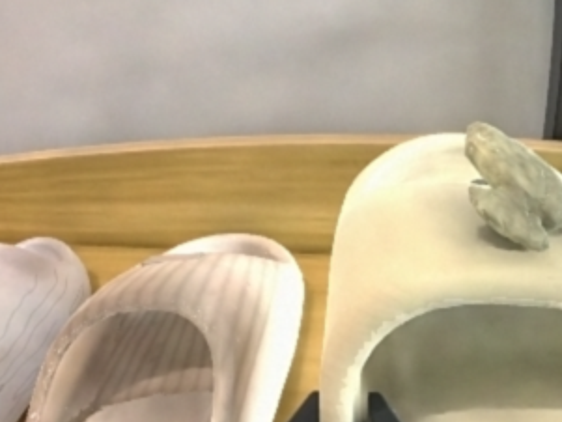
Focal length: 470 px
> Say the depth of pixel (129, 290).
7.2 inches
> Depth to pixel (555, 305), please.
2.7 inches
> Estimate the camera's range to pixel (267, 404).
7.5 inches
